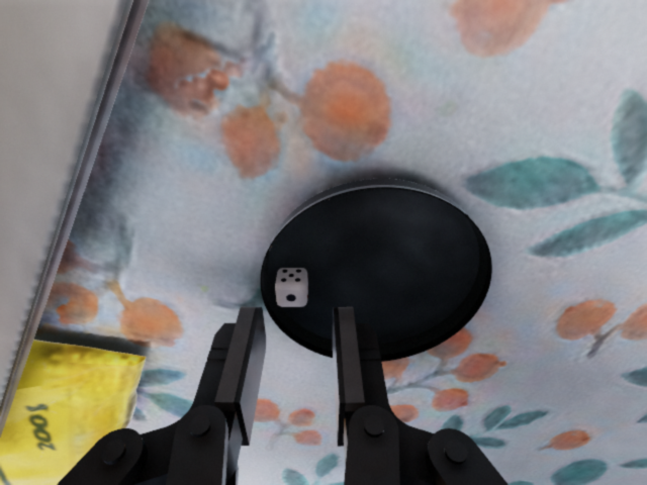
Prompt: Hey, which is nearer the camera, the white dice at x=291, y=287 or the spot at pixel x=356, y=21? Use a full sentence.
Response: Weighing the white dice at x=291, y=287 against the spot at pixel x=356, y=21 for camera distance, the nearer is the spot at pixel x=356, y=21.

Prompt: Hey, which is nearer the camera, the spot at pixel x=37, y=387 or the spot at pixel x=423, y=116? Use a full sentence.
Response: Weighing the spot at pixel x=37, y=387 against the spot at pixel x=423, y=116 for camera distance, the nearer is the spot at pixel x=423, y=116.

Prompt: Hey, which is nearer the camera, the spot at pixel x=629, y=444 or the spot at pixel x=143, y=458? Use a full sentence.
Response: Weighing the spot at pixel x=629, y=444 against the spot at pixel x=143, y=458 for camera distance, the nearer is the spot at pixel x=143, y=458.

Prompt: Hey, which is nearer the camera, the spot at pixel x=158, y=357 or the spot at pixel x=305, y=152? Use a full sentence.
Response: Weighing the spot at pixel x=158, y=357 against the spot at pixel x=305, y=152 for camera distance, the nearer is the spot at pixel x=305, y=152.

